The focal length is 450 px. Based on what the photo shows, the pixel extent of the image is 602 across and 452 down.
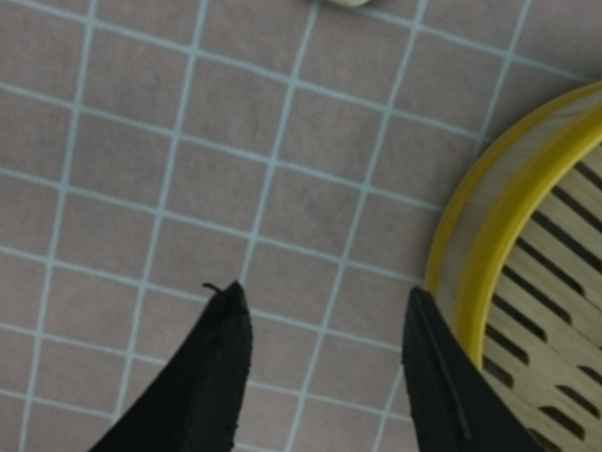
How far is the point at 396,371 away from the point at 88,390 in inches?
6.55

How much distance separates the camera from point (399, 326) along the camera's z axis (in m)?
0.23

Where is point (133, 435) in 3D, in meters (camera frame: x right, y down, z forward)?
(-0.026, 0.033, 0.073)

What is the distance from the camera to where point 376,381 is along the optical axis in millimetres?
242

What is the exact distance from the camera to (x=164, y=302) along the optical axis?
0.24m

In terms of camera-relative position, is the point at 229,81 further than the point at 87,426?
No

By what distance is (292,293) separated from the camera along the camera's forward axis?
9.27 inches

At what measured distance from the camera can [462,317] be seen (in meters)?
0.17

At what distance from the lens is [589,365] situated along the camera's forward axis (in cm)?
20.6

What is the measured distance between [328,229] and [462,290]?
0.08m

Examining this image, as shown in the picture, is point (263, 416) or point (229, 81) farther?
point (263, 416)

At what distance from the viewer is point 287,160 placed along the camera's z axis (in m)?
0.22

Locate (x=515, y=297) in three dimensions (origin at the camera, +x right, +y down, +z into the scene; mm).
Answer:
(101, 34, 202)

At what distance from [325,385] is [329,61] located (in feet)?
0.55

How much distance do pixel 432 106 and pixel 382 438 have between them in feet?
0.59

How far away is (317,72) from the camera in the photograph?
215 mm

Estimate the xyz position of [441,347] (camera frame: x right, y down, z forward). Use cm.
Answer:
(2.8, 2.4, 8.6)

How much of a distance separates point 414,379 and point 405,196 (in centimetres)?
13.5

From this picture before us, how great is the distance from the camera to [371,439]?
0.815ft

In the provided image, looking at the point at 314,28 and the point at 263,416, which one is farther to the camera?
the point at 263,416

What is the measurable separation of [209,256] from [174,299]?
0.03m
